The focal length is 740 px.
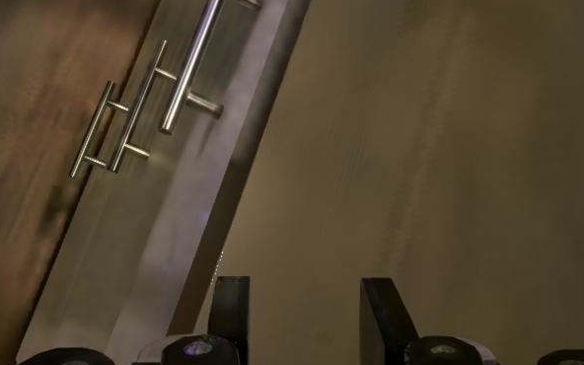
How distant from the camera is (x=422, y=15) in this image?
0.37 m

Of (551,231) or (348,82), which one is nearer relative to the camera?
(348,82)

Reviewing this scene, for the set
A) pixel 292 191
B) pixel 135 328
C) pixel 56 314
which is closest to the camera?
pixel 292 191

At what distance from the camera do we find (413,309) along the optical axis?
1.159 feet

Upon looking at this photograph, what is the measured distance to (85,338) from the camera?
1.973 ft

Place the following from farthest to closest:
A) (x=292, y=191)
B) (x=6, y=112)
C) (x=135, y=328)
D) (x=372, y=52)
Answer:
(x=6, y=112)
(x=135, y=328)
(x=372, y=52)
(x=292, y=191)

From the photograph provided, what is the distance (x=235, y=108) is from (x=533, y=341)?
20.5 cm

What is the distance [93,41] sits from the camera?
1.21 m

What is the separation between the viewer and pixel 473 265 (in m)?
0.37

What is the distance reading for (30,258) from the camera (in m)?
1.14

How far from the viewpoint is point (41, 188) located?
115.8cm

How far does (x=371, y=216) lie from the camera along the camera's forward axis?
1.141ft

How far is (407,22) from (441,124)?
5.3 centimetres

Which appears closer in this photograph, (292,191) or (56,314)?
(292,191)

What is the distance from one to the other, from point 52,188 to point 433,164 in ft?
3.02

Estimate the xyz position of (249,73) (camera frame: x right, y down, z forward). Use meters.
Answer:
(-0.025, -0.064, 0.432)

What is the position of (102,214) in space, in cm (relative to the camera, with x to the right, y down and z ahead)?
(-20.5, 3.5, 78.7)

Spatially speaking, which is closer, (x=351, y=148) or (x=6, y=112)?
(x=351, y=148)

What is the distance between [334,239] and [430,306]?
0.06 meters

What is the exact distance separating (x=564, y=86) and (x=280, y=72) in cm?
16.2

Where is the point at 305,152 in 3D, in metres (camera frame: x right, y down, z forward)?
(0.006, -0.014, 0.337)

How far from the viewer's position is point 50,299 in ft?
3.00

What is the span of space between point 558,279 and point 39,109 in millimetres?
962
